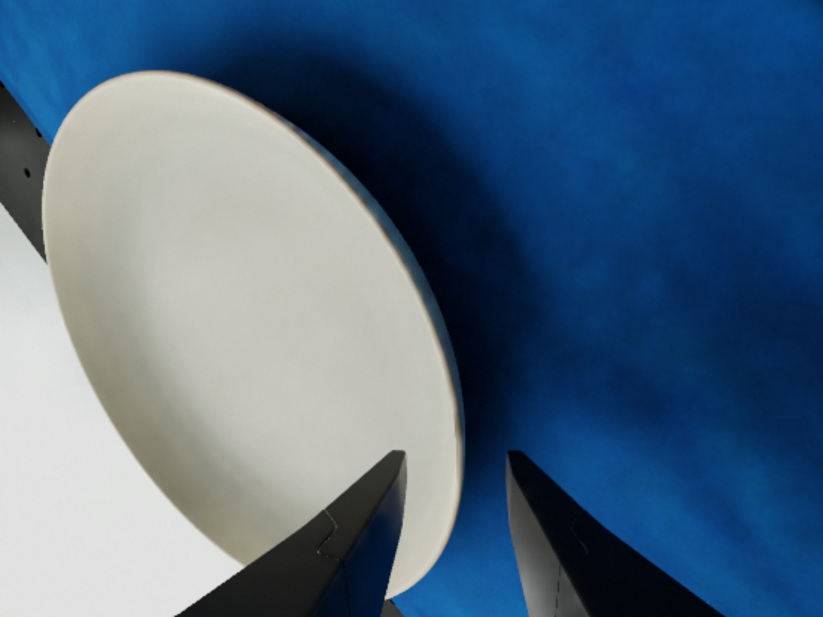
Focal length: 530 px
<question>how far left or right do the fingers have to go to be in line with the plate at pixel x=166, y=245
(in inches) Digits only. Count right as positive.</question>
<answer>-4.8</answer>
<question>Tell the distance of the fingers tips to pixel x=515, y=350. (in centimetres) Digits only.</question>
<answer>3.6</answer>
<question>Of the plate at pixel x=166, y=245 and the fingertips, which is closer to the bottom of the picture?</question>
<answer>the fingertips</answer>
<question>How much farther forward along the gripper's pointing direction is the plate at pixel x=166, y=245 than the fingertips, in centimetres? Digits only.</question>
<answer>9.5</answer>
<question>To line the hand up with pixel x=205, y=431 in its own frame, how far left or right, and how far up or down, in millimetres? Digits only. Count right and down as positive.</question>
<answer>(-121, 61)</answer>
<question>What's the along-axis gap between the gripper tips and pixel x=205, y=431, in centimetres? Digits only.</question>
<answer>9.1</answer>
